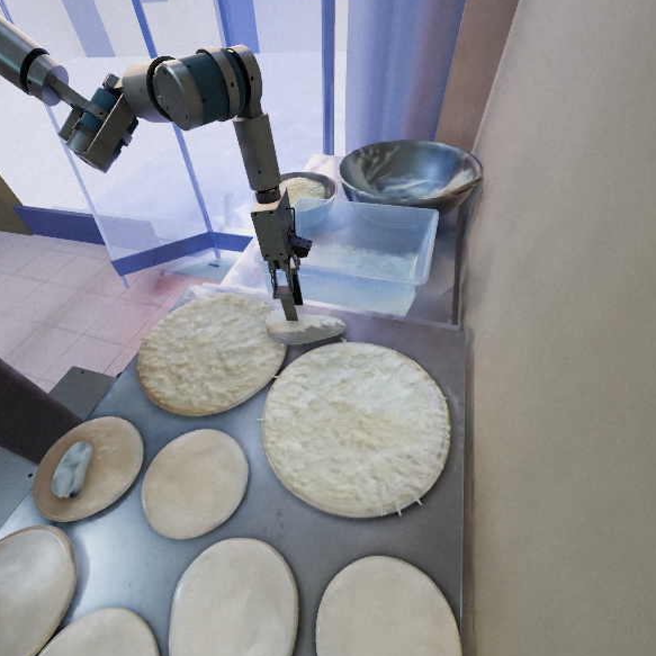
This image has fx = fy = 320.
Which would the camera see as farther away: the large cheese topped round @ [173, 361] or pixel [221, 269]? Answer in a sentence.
Between pixel [221, 269] and the large cheese topped round @ [173, 361], the one that lies farther from the camera is pixel [221, 269].
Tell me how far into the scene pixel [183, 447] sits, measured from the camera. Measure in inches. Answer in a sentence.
Along the camera's viewing axis, pixel [183, 447] is 18.3 inches out.
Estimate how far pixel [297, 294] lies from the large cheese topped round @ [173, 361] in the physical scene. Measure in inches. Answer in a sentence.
The large cheese topped round @ [173, 361] and pixel [297, 294] sit about 10.5 inches from each other.
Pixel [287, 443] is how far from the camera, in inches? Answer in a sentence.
The camera is separated from pixel [287, 443] by 18.2 inches.
